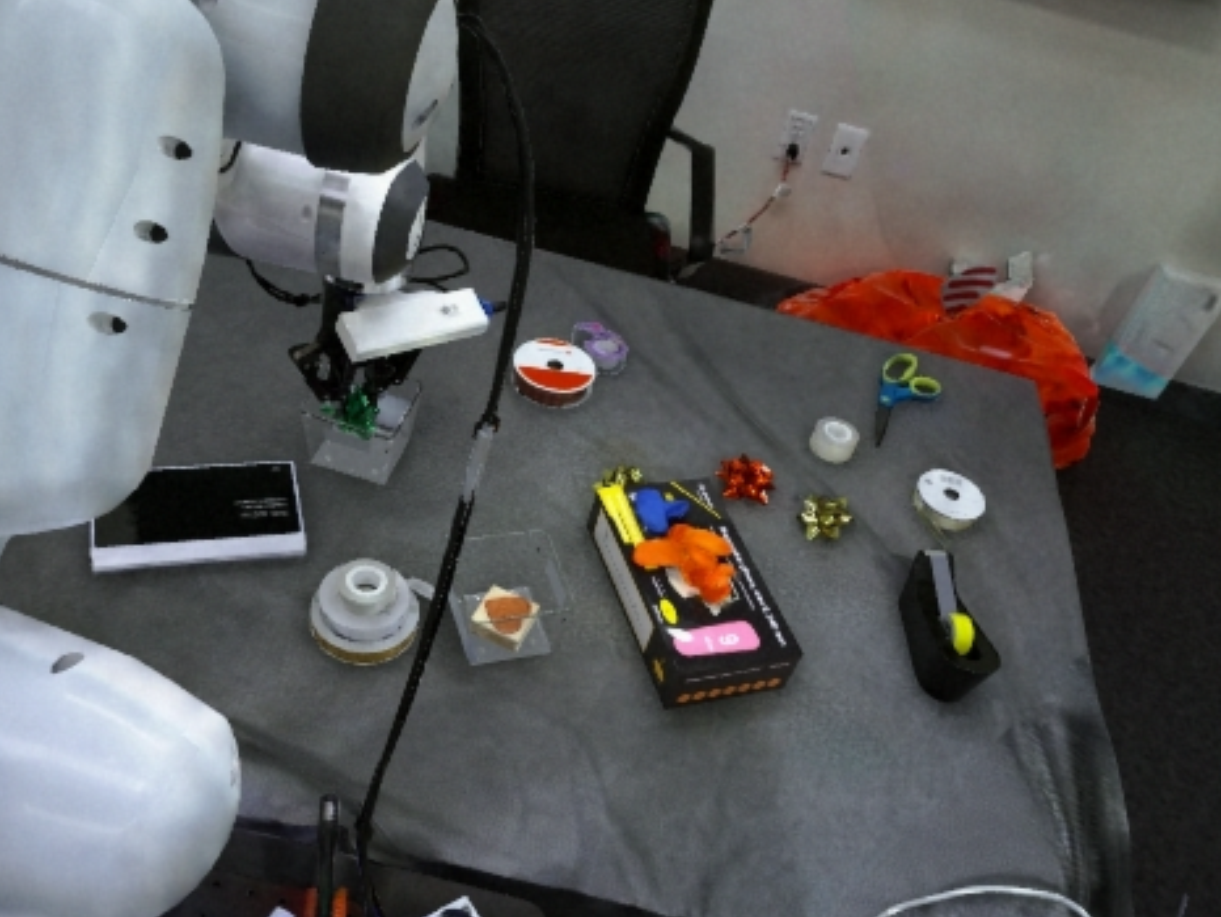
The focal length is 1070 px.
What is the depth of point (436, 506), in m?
1.132
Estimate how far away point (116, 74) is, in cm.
34.8
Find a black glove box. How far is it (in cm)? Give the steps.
Position in the image: (693, 617)
Endpoints: (626, 616), (754, 561)
Size in pixels = sqrt((754 - 626)^2 + (616 - 561)^2) = 139 px
Physical size: about 14.1 cm
Distance = focal length * physical size / size in pixels = 1070 * 14.1 / 139 = 108.5 cm
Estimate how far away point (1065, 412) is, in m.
2.176
